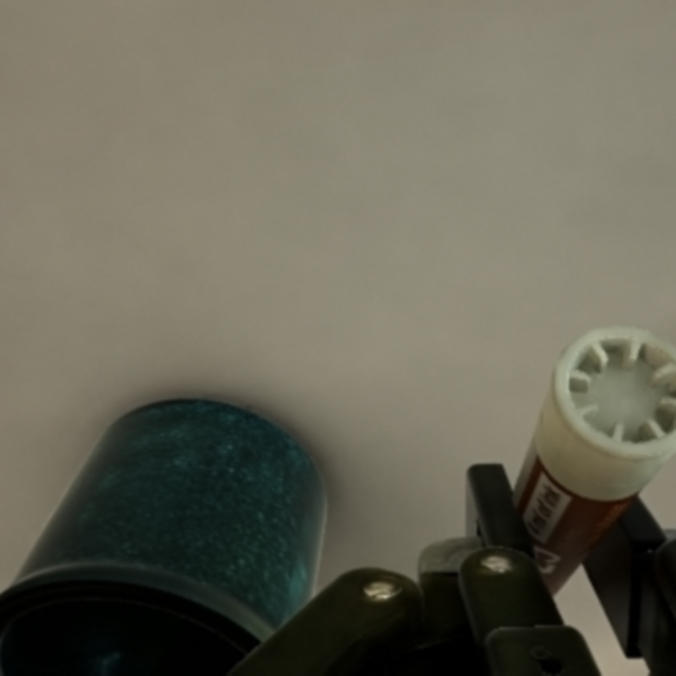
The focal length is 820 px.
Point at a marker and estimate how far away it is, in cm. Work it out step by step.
Pixel: (646, 385)
Edge pixels: (541, 411), (639, 493)
Apparent size = √((639 − 541)² + (493 − 411)²) = 128 px
Physical size ≈ 1.9 cm
Depth = focal length × physical size / apparent size = 820 × 1.9 / 128 = 12.2 cm
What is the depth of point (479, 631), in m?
0.107
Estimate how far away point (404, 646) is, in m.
0.115
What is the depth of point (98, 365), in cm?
30.6
